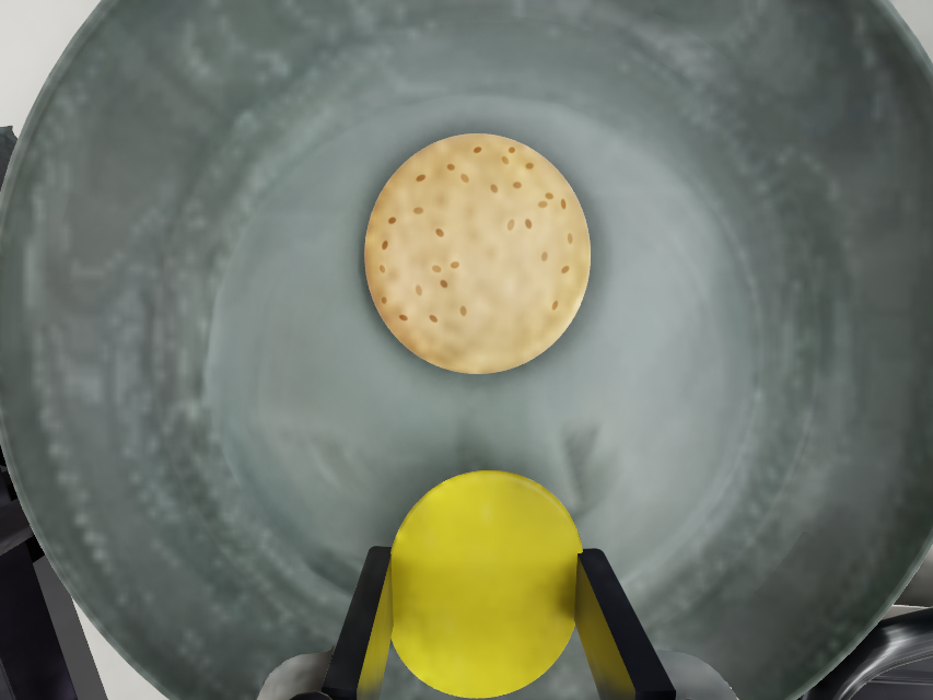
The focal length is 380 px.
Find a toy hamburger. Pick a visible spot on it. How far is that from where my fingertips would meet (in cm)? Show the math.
Where the fingertips would meet: at (483, 571), depth ~ 10.9 cm
Toy hamburger: at (509, 268), depth ~ 9.5 cm
Forward = object depth - fingertip depth = 9.5 - 10.9 = -1.4 cm
Right of the fingertips ~ 0.6 cm
Down from the fingertips ~ -8.5 cm
Total distance = sqrt(forward**2 + right**2 + down**2) = sqrt((-1.4)**2 + 0.6**2 + (-8.5)**2) = 8.6 cm
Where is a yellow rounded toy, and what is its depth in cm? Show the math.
Pixel: (500, 562)
Edge pixels: (391, 584), (575, 584)
Span in pixels = 575 - 391 = 184 px
Real span ~ 5.0 cm
Distance = focal length * real span / span in pixels = 380 * 5.0 / 184 = 10.3 cm
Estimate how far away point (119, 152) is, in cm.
9.3
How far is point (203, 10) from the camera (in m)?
0.085
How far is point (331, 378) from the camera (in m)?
0.124
